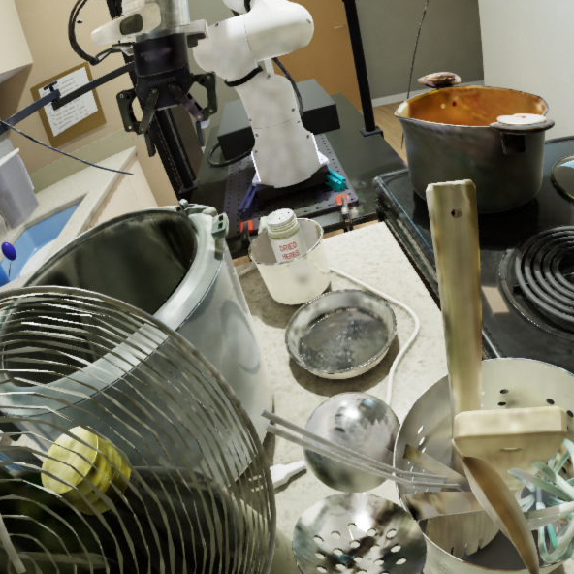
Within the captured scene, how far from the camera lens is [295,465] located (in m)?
0.371

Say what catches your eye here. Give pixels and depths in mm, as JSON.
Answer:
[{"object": "wire mesh strainer", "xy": [87, 294], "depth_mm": 116}, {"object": "steel skimmer", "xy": [404, 526], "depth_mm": 149}, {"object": "wooden utensil", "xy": [460, 263], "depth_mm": 181}]

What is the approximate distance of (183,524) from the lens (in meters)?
0.176

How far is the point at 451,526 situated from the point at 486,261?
0.343 meters

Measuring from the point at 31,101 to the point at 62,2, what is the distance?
473 mm

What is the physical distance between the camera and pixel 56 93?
76.3 centimetres

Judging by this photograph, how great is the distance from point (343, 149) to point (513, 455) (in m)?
1.081

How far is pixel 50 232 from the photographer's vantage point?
148.9 cm

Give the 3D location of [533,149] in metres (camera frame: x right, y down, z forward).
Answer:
(0.325, -0.191, 0.455)

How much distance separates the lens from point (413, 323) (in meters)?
0.478

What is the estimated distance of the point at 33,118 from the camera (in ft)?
5.235

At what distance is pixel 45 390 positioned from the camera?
0.824 feet

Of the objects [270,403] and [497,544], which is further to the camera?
[270,403]

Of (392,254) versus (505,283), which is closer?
(505,283)

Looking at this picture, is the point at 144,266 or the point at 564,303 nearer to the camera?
the point at 564,303

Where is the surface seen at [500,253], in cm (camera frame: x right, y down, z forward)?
(27.4, -4.5, 47.3)

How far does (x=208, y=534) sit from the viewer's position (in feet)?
0.598

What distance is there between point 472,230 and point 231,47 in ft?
2.381
